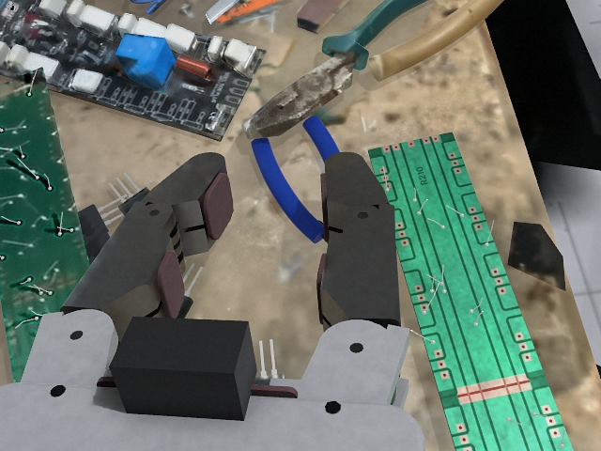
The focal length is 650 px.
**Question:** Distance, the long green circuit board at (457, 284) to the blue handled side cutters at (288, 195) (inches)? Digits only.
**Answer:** 4.2

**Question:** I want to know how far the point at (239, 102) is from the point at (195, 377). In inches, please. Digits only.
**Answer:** 9.8

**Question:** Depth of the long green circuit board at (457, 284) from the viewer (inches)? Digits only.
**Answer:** 13.2

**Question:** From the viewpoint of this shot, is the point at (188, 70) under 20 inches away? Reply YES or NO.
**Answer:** YES

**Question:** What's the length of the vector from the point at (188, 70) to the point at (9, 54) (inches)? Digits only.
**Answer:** 5.1

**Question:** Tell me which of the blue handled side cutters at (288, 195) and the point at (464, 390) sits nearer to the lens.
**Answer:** point at (464, 390)

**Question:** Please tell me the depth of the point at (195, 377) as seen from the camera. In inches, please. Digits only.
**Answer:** 7.9

